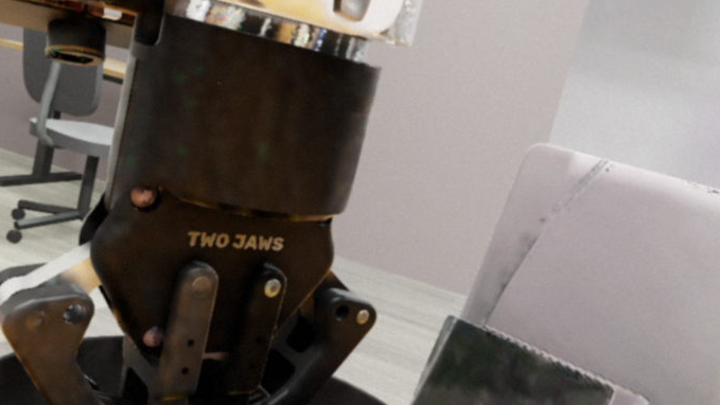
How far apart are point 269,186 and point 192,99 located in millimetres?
31

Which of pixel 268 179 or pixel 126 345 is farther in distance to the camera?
pixel 126 345

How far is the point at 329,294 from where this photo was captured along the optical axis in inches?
10.82

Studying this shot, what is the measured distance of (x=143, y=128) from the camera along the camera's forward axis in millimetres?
216

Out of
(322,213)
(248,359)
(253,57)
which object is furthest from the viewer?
(248,359)

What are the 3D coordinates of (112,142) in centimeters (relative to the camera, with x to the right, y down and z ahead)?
(-7.2, -1.8, 23.1)

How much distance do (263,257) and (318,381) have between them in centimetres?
5.5

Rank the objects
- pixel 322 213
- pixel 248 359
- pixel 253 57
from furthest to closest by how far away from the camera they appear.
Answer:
pixel 248 359 → pixel 322 213 → pixel 253 57

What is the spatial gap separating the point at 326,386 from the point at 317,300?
0.08 meters

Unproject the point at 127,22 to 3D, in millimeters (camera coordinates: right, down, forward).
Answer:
(-82, -63, 277)

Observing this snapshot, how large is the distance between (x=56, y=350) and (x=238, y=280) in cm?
5.7

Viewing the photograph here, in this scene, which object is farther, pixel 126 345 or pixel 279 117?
pixel 126 345

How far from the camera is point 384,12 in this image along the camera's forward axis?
0.20m

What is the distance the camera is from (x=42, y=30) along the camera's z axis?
0.939 ft

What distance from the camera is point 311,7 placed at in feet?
0.51

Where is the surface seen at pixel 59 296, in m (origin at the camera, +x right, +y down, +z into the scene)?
(-0.081, 0.025, 0.213)

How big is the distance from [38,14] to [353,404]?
0.644ft

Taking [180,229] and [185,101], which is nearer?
[185,101]

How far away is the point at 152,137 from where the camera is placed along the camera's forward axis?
0.21 m

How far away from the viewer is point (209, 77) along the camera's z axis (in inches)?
8.11

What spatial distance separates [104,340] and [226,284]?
11.1 centimetres

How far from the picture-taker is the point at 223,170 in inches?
8.28

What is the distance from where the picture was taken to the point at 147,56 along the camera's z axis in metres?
0.21
